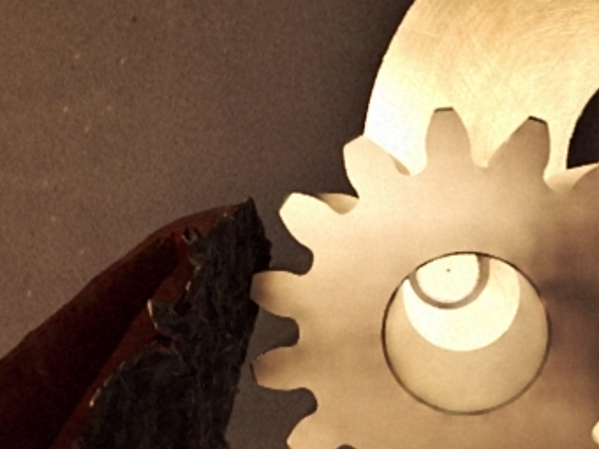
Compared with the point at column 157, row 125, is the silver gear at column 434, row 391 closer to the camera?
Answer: Yes
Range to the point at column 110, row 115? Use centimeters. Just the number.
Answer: 15.3
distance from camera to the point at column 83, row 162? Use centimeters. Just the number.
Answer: 15.5
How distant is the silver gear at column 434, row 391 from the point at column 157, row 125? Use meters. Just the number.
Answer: 0.109
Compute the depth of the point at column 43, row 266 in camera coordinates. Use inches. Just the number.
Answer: 6.3
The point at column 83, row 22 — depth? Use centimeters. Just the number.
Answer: 15.4
